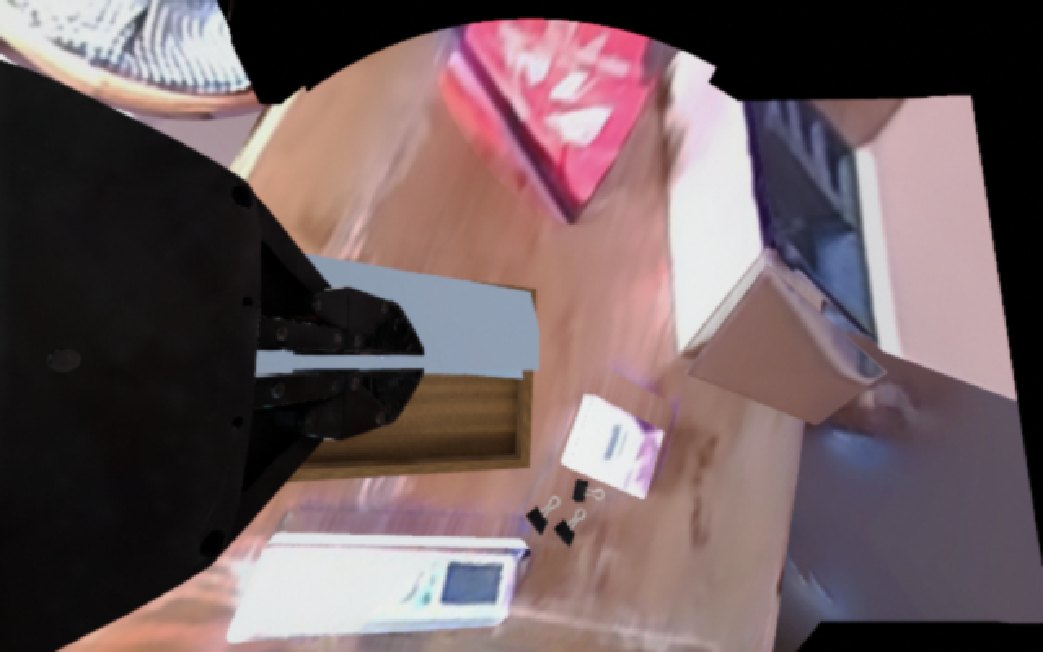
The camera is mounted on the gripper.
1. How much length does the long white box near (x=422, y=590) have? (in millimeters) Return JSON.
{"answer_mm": 198}
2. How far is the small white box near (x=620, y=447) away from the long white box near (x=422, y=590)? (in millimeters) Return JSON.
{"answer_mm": 209}
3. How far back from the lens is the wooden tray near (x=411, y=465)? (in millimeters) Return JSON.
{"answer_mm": 269}
